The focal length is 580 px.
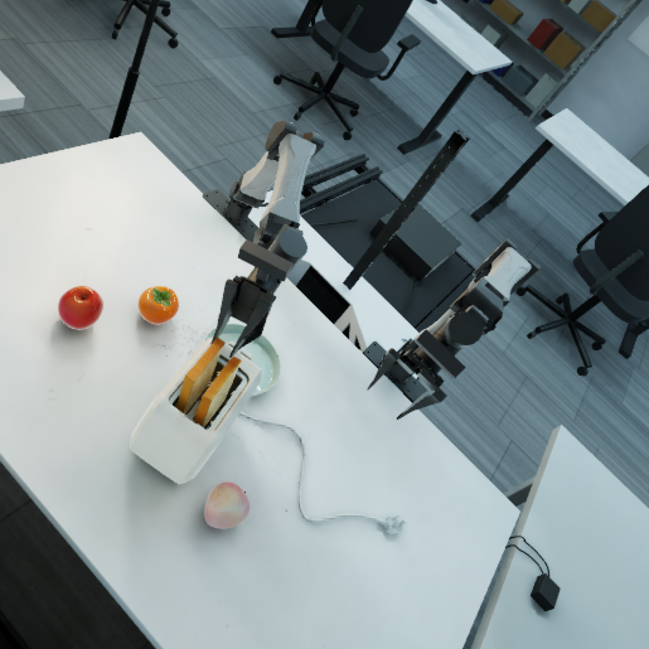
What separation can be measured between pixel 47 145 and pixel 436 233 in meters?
1.697

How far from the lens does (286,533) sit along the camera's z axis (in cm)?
107.9

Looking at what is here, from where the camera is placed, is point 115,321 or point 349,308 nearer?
point 115,321

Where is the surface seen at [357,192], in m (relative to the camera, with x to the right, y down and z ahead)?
(0.114, -0.463, 2.010)

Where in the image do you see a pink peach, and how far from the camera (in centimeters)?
[223, 504], 97.9 centimeters

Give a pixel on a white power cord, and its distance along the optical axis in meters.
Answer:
[396,526], 1.180 meters

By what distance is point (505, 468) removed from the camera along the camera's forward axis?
2.629 metres

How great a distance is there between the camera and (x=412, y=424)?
1.413 m

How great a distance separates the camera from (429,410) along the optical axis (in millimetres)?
2607

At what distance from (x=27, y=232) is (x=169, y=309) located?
0.346 meters

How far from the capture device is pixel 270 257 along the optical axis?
0.962 metres

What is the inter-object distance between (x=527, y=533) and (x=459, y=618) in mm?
308

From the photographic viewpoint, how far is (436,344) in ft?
3.190

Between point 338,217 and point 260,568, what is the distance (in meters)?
1.155

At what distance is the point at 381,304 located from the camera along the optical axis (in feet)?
5.393

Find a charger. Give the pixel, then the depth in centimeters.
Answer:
(550,591), 126.0 centimeters

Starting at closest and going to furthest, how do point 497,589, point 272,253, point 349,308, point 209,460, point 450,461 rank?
point 272,253
point 209,460
point 497,589
point 450,461
point 349,308

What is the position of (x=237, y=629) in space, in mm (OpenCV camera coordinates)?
(-141, 492, 938)

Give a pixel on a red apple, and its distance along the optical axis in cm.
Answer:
(71,306), 105.6 cm

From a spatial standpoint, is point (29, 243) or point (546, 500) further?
point (546, 500)

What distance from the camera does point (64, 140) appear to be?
2.481 m
